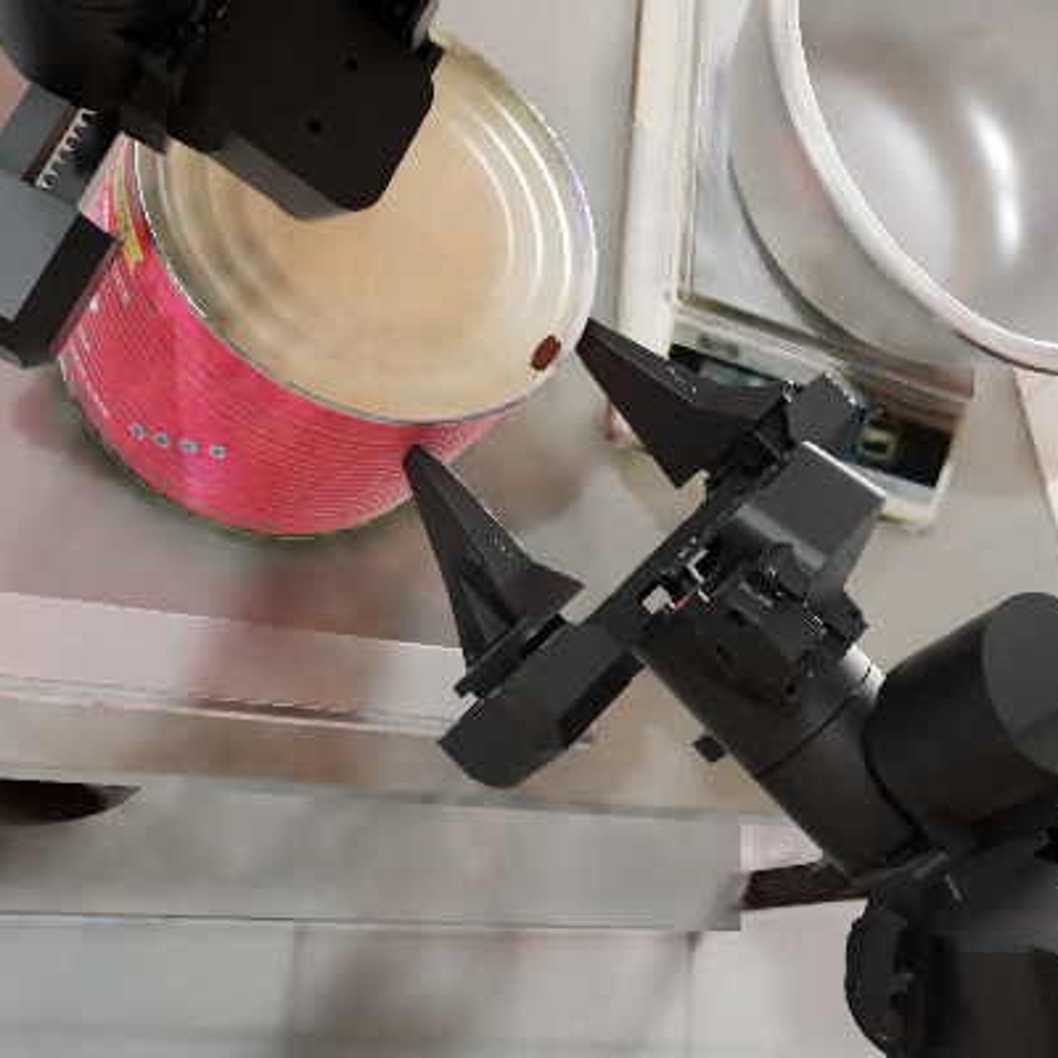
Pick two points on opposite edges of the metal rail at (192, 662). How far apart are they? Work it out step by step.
Real size ≈ 3.4 cm
Opposite edges: (186, 713), (198, 616)
Apparent size = √((198 - 186)² + (713 - 616)²) = 98 px
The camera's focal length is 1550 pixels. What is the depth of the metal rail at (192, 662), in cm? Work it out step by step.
Distance = focal length × real size / apparent size = 1550 × 3.4 / 98 = 53.8 cm
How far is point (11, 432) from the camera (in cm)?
52.8
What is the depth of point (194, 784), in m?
0.547
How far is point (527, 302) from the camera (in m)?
0.521
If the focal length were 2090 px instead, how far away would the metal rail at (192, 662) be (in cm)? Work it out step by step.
Distance = focal length × real size / apparent size = 2090 × 3.4 / 98 = 72.5 cm
